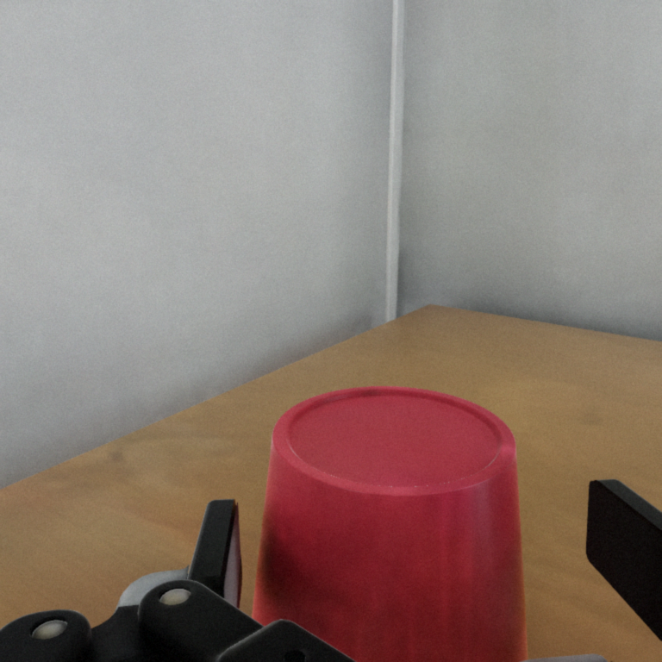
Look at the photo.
Say which is more distant from the camera: the surface at [133, 88] or the surface at [427, 15].
=> Between the surface at [133, 88] and the surface at [427, 15], the greater distance from the camera belongs to the surface at [427, 15].
Compare the depth of the surface at [610, 53] and the surface at [16, 286]; which is closer to the camera?
=> Comparing the surface at [610, 53] with the surface at [16, 286], the nearer to the camera is the surface at [16, 286].
Tell me the distance from the viewpoint to the surface at [536, 261]. Round it.
=> The camera's distance to the surface at [536, 261] comes out to 56 centimetres.
Camera-to-surface at [552, 649] range? Round it.
=> As far as I can tell, the surface at [552, 649] is 19 centimetres from the camera.
How far away from the viewer does the surface at [185, 76] sit? Round it.
=> Measured from the camera, the surface at [185, 76] is 41 centimetres away.
